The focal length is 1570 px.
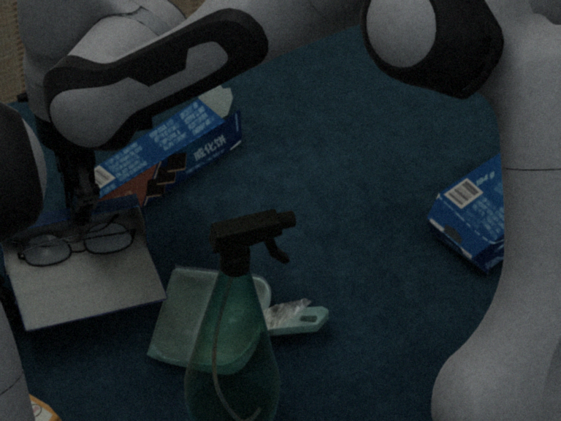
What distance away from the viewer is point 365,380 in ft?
5.63

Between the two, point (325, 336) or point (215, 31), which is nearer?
point (215, 31)

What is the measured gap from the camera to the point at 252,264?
183.1 centimetres

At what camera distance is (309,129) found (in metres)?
1.99

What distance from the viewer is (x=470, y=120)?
79.16 inches

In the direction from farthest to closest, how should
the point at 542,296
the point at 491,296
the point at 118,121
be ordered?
the point at 491,296
the point at 118,121
the point at 542,296

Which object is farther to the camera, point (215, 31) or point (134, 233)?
point (134, 233)

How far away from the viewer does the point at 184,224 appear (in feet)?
6.14

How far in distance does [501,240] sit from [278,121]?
0.35m

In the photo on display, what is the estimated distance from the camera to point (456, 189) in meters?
1.86

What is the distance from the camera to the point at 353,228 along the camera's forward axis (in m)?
1.87

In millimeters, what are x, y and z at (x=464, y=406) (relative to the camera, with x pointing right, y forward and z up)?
(144, 1232, -153)

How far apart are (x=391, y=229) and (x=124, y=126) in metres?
0.51

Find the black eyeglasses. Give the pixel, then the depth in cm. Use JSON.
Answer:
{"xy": [47, 249], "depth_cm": 176.4}

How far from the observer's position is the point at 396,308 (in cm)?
178.9

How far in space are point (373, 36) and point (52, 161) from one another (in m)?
0.79

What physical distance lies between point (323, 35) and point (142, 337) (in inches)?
19.90

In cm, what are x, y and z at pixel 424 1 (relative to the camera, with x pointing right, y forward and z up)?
(11.1, 120.4, 16.1)

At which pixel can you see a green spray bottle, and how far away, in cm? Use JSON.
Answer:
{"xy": [229, 370], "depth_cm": 155.6}
